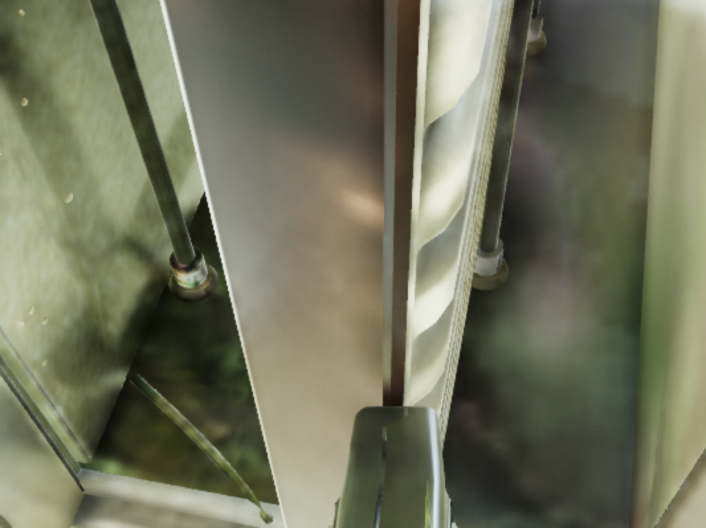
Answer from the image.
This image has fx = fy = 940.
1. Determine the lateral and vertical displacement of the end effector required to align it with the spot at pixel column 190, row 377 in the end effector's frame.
left 7.3 centimetres; down 5.6 centimetres
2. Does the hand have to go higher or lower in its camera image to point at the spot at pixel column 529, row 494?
down
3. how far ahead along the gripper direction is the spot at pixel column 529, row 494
about 14.3 centimetres
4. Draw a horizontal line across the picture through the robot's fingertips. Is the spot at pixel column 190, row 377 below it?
no
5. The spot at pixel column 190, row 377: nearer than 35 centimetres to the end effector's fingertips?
yes
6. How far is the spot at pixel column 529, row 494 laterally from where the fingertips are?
right 3.5 centimetres
